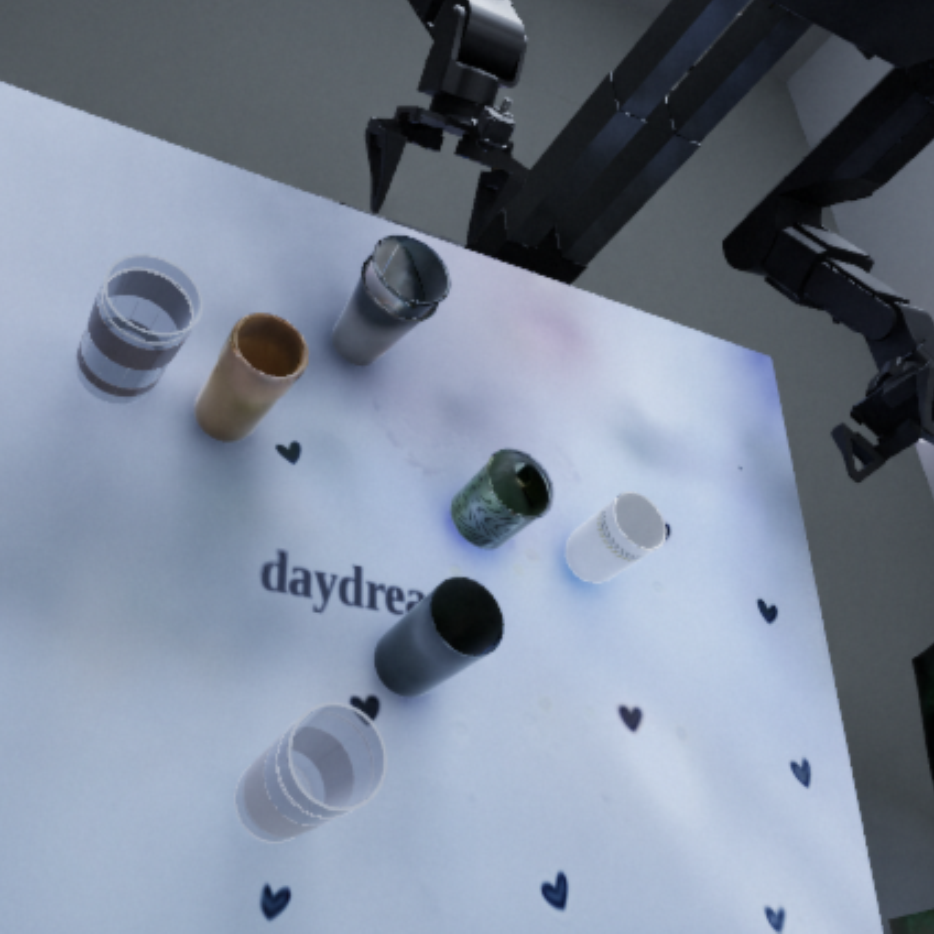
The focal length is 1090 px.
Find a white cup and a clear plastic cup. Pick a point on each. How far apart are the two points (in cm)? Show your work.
White cup: pixel (593, 542), depth ~ 107.1 cm
Clear plastic cup: pixel (324, 756), depth ~ 82.7 cm
Gap in the image plane ~ 26.7 cm
Depth gap = 107.1 - 82.7 = 24.4 cm
Straight-line distance = sqrt(gap in the image plane**2 + depth gap**2) = sqrt(26.7**2 + 24.4**2) = 36.2 cm
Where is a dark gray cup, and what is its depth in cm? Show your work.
Position in the image: (406, 657)
Opposite edges: (385, 686), (492, 595)
Span in the image = sqrt((492 - 385)**2 + (686 - 595)**2) = 140 px
True span ~ 12.4 cm
Distance from the camera = focal length * true span / span in the image = 1090 * 12.4 / 140 = 96.5 cm
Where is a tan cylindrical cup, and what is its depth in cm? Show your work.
Position in the image: (234, 393)
Opposite edges: (215, 362), (283, 396)
Span in the image = sqrt((283 - 215)**2 + (396 - 362)**2) = 76 px
True span ~ 6.5 cm
Distance from the camera = focal length * true span / span in the image = 1090 * 6.5 / 76 = 93.2 cm
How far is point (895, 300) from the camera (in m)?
1.333
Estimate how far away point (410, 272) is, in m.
1.085
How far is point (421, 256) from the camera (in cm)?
107.1
